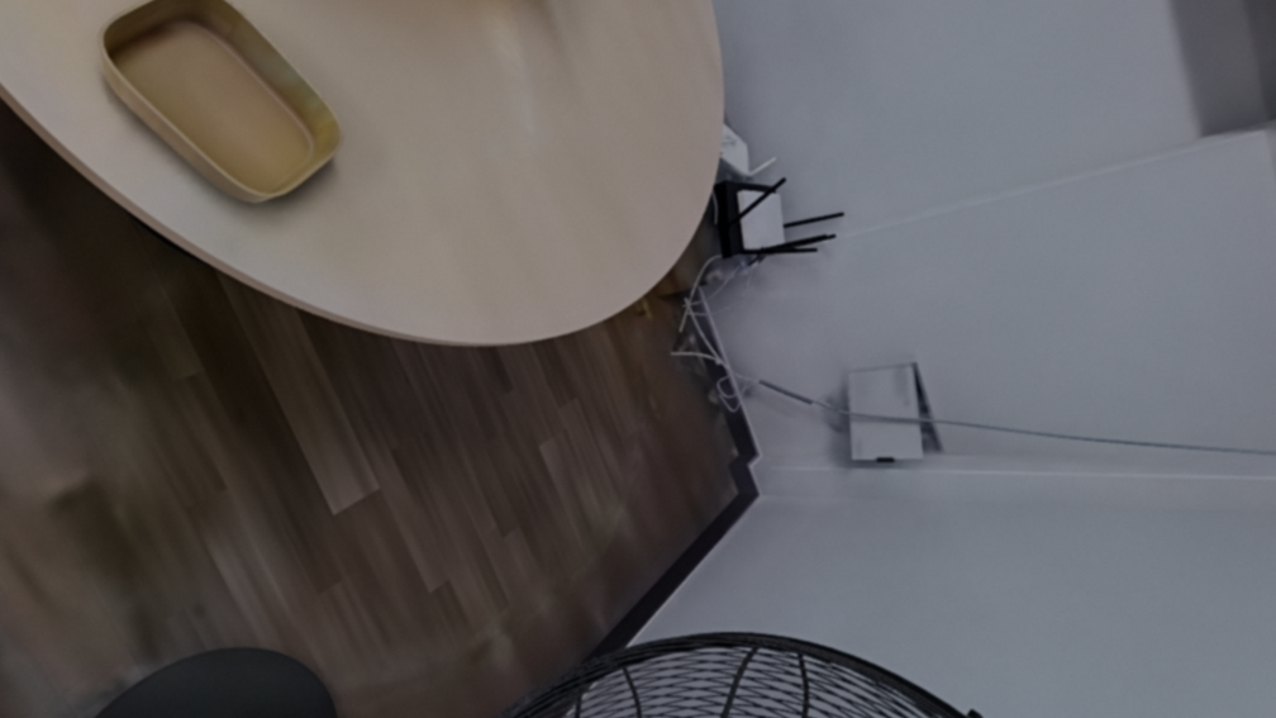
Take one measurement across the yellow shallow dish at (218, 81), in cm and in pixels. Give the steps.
Physical size ≈ 12.4 cm
Edges: (166, 141), (269, 38)
Apparent size = √((269 - 166)² + (141 - 38)²) = 146 px
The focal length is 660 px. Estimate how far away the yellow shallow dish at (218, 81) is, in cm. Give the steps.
Depth = focal length × physical size / apparent size = 660 × 12.4 / 146 = 56.1 cm
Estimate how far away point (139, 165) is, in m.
0.54
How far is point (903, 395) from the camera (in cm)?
174.2
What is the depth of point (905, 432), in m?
1.72
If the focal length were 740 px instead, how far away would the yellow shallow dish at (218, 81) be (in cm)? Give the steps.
Depth = focal length × physical size / apparent size = 740 × 12.4 / 146 = 62.8 cm
